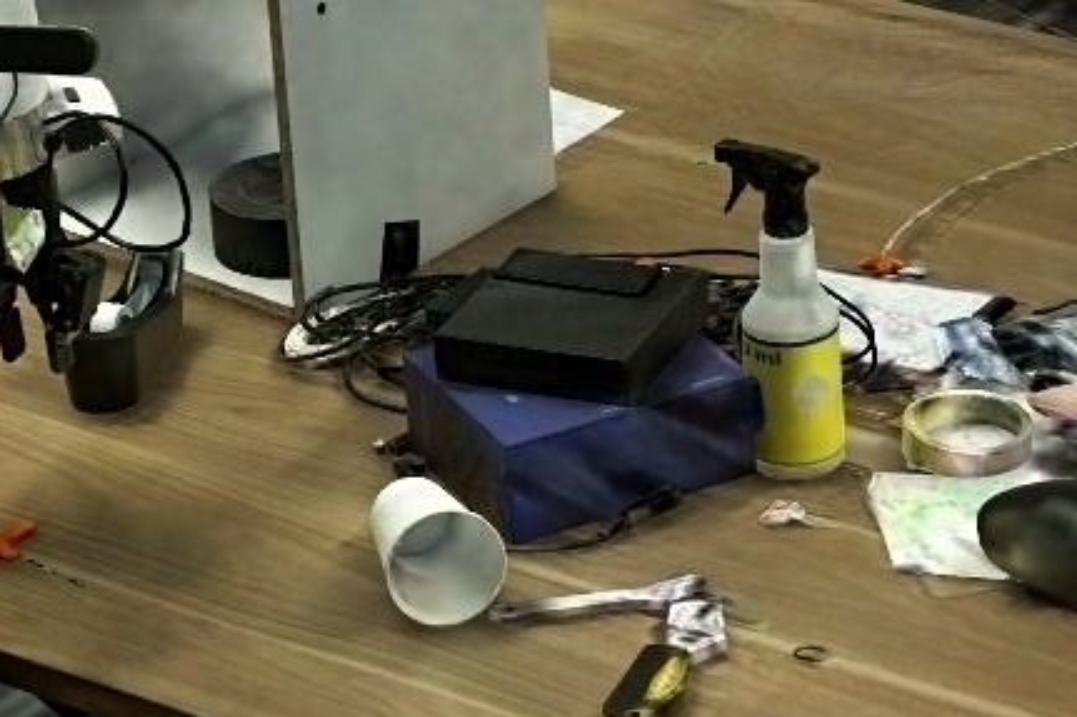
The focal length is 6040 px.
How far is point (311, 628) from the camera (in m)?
4.237
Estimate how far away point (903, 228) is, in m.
4.660
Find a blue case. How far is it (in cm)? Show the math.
Location: (521, 480)
Opposite edges: (409, 449), (754, 430)
Size in pixels = √((754 − 409)² + (449 − 430)²) = 346 px
Actual size ≈ 25.6 cm
Depth = focal length × actual size / size in pixels = 6040 × 25.6 / 346 = 446.9 cm
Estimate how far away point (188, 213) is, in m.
4.206
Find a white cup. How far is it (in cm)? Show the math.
Location: (446, 553)
Opposite edges: (382, 563), (498, 534)
Size in pixels = √((498 − 382)² + (563 − 534)²) = 120 px
Actual size ≈ 8.5 cm
Depth = focal length × actual size / size in pixels = 6040 × 8.5 / 120 = 427.8 cm
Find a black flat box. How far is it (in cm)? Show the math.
Location: (563, 313)
Opposite edges: (427, 315), (694, 337)
Size in pixels = √((694 − 427)² + (337 − 315)²) = 268 px
Actual size ≈ 19.5 cm
Depth = focal length × actual size / size in pixels = 6040 × 19.5 / 268 = 439.5 cm
